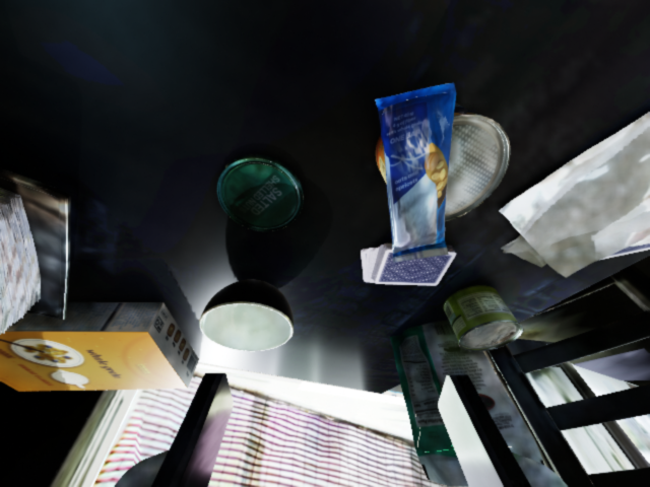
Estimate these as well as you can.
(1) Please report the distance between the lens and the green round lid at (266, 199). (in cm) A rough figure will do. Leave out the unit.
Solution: 26
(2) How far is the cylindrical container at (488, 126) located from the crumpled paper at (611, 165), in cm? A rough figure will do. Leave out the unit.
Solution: 19
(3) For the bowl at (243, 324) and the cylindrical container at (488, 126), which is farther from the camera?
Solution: bowl
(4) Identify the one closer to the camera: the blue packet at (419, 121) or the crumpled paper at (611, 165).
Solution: blue packet
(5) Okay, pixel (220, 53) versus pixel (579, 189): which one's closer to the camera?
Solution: pixel (220, 53)
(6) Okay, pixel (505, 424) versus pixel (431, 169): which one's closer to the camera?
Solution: pixel (431, 169)
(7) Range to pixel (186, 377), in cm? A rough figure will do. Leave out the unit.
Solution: 45
